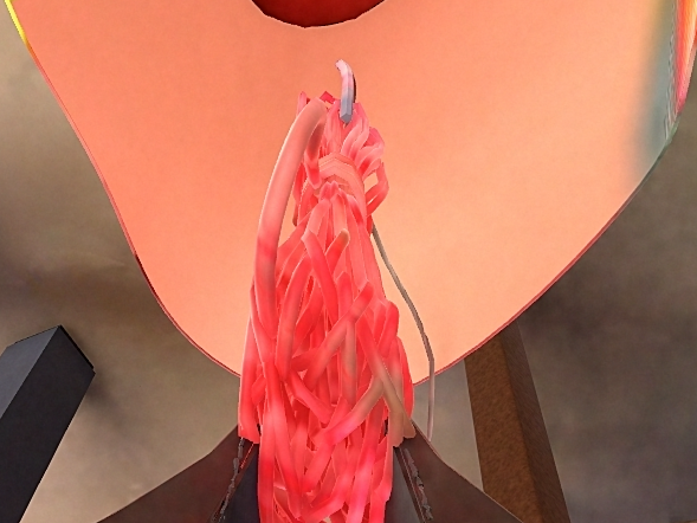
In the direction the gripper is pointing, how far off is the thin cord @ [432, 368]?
63 millimeters
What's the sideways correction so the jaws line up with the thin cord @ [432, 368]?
Right 29 millimeters
